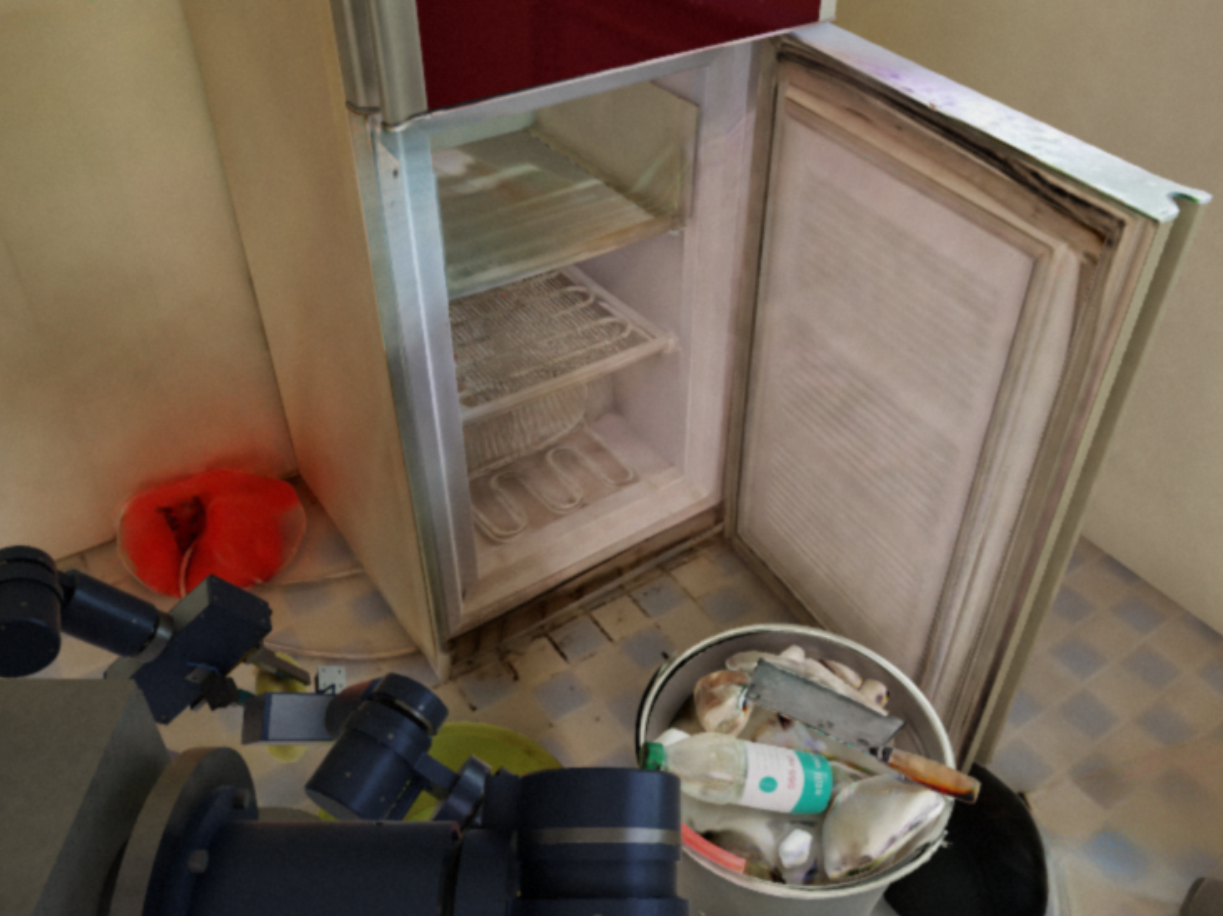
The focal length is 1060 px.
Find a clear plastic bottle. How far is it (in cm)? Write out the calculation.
Position in the image: (713, 770)
Opposite edges: (662, 759), (830, 787)
Size in the image = sqrt((830 - 662)^2 + (787 - 759)^2) = 170 px
Physical size ≈ 17.4 cm
Depth = focal length * physical size / size in the image = 1060 * 17.4 / 170 = 108.5 cm
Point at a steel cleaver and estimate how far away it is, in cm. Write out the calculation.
Position in the image: (831, 709)
Opposite edges: (752, 675), (980, 785)
Size in the image = sqrt((980 - 752)^2 + (785 - 675)^2) = 253 px
Physical size ≈ 26.3 cm
Depth = focal length * physical size / size in the image = 1060 * 26.3 / 253 = 110.2 cm
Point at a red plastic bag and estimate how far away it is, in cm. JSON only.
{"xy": [222, 531], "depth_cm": 163.6}
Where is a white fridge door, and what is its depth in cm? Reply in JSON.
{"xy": [930, 538], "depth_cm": 119.0}
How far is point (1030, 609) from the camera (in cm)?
114.1
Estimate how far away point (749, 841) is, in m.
1.070
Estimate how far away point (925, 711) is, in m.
1.153
